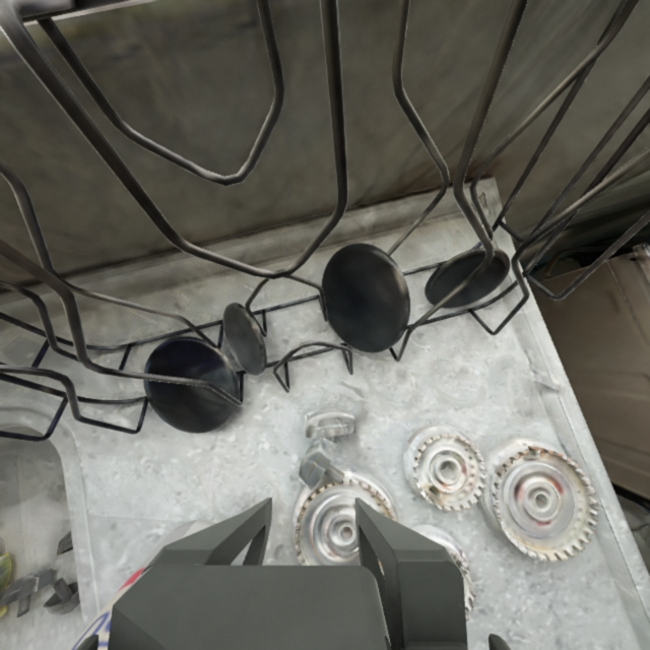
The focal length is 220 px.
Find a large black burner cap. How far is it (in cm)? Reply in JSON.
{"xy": [359, 302], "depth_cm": 18.7}
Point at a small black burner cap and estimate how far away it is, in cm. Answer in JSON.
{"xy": [247, 341], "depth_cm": 18.7}
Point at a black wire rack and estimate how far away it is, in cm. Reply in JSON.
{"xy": [15, 27], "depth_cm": 3.9}
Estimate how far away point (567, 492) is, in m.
0.197
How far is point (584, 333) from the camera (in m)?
0.442
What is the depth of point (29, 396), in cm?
21.9
